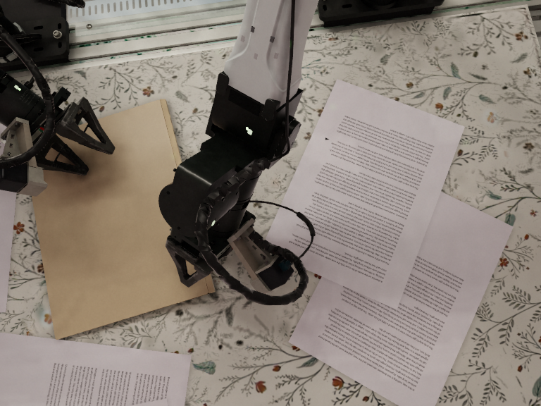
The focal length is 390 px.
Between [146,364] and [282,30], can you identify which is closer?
[282,30]

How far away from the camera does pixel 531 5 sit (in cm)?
63.9

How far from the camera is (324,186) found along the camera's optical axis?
0.592 meters

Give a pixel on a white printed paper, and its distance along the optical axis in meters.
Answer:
[468, 259], 0.559 meters

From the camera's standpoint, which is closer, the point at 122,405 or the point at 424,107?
the point at 122,405

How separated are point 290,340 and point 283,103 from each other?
0.340 metres

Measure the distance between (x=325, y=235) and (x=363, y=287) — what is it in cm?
9.2

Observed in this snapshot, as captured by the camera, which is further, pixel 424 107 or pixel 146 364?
pixel 424 107

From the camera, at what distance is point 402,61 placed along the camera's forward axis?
2.066ft

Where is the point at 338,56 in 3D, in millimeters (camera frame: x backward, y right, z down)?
(-638, 110, -239)

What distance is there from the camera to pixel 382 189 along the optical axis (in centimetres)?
58.6

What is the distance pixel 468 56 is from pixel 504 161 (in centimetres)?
17.9

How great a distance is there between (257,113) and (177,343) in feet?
1.194

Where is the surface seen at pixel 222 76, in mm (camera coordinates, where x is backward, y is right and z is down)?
(-361, -44, -116)

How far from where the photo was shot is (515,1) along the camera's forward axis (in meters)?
0.647

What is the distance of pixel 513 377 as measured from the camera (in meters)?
0.527

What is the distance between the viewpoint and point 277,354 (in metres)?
0.550

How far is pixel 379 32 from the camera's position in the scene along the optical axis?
2.108 ft
